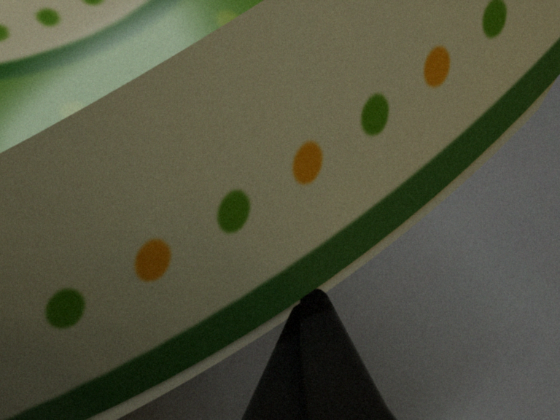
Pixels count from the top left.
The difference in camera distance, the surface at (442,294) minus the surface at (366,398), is 7.6 in.
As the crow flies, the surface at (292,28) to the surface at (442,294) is 8.2 in.
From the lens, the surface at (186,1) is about 2.8 in away.
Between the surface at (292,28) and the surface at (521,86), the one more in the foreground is the surface at (292,28).
